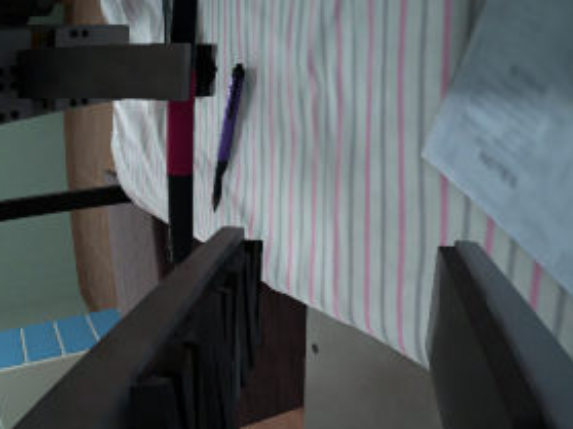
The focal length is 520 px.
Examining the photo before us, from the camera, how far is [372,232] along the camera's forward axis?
304mm

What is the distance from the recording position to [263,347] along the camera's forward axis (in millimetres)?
1075

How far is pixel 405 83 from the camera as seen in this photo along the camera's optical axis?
0.266 metres

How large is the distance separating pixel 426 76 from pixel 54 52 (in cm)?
17.5

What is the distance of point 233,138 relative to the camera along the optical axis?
0.461m

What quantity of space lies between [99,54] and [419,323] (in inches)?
8.28

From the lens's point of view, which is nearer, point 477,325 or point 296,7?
point 477,325

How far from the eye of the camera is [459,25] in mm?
229

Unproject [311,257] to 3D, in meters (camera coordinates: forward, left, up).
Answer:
(0.362, -0.017, -0.030)

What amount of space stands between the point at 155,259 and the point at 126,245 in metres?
0.246

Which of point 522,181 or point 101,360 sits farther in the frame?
point 522,181

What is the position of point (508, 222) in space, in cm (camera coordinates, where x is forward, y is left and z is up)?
(21.0, -9.5, -0.3)

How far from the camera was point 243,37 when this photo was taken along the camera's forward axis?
42.5 centimetres

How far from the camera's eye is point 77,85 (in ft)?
0.616

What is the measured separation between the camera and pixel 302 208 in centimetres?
36.7

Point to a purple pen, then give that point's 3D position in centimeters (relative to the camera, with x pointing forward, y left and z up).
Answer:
(231,122), at (44.3, 4.8, 7.9)

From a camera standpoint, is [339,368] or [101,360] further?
[339,368]
